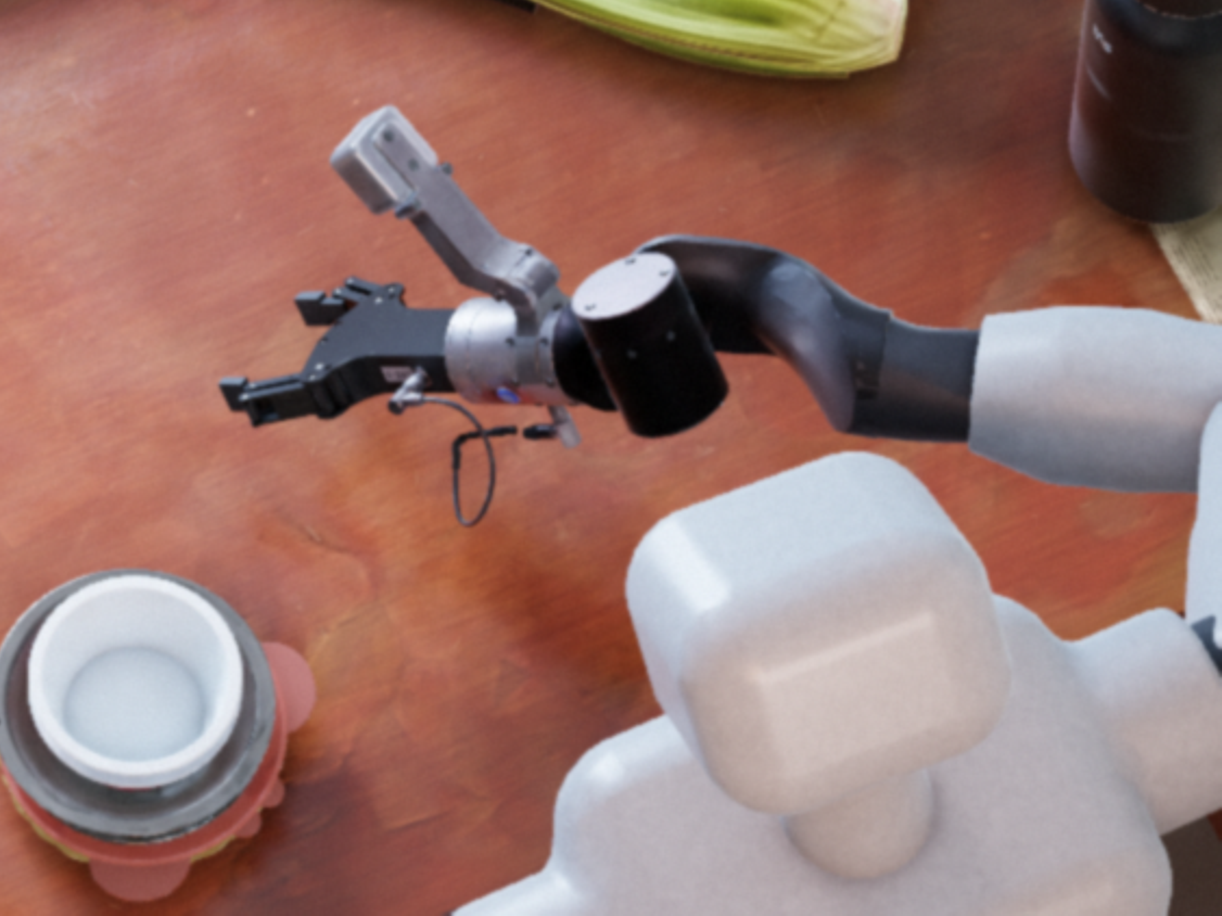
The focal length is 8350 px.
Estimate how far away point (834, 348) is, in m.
4.282
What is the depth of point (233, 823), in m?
4.425
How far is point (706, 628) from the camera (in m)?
3.743
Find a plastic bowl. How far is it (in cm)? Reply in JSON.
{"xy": [94, 665], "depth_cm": 444.0}
